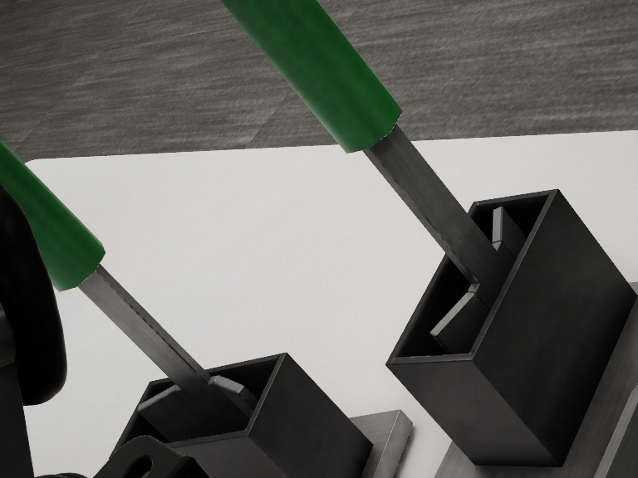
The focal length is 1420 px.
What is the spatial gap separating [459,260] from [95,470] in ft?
0.609

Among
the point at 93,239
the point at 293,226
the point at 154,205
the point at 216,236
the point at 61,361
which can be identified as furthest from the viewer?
the point at 154,205

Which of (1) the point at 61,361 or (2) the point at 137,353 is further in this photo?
(2) the point at 137,353

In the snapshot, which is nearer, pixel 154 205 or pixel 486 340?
pixel 486 340

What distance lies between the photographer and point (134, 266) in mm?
531

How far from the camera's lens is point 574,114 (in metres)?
1.896

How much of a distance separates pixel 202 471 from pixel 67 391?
28.5 centimetres

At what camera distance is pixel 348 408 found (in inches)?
14.97

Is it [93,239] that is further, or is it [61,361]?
[93,239]

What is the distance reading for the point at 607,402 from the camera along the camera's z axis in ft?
1.016

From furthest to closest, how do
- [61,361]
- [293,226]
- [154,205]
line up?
[154,205], [293,226], [61,361]

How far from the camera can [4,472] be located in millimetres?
112

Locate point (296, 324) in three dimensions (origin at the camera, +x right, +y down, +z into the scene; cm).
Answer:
(-0.7, 2.6, 42.9)

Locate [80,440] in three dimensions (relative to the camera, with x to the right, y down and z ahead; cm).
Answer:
(-7.7, 6.5, 46.1)

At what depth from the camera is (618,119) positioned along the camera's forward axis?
182.3 cm

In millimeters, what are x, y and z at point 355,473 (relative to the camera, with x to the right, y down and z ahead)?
(9, 57, 344)

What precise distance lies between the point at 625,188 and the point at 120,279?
0.222 meters

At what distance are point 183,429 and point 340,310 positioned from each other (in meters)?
0.078

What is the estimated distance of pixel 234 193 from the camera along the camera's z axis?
52.2 centimetres

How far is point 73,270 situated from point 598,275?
0.118 m

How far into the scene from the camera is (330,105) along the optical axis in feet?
0.903

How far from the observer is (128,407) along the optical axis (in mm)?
457
